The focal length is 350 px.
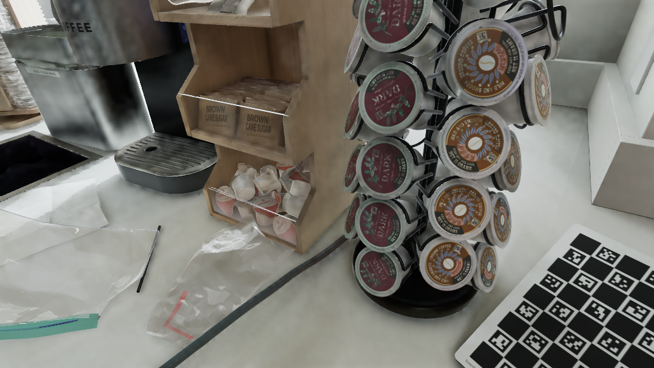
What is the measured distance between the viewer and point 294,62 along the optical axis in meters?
0.51

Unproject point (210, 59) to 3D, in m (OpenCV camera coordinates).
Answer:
(-0.147, -0.158, 0.439)

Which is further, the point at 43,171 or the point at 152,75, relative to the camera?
the point at 43,171

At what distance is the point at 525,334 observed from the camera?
313mm

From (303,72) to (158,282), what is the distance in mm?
295

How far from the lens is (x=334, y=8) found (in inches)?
14.29

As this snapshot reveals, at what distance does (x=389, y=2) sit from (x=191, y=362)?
345mm

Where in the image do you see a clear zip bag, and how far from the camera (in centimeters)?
(50, 294), 35.5 centimeters

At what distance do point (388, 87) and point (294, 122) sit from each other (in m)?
0.13

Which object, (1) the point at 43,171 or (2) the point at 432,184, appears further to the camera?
(1) the point at 43,171

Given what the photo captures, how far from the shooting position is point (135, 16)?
0.49 m

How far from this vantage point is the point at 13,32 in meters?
0.70

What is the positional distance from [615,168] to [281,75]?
488mm

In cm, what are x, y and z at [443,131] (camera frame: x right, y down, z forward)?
(8.1, -3.6, 24.0)

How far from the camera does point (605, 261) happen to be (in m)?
0.34

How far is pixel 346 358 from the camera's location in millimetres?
325

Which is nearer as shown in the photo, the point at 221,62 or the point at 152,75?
the point at 221,62

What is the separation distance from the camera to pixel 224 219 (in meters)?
0.50

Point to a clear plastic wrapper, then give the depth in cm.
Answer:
(221, 283), 38.9 cm
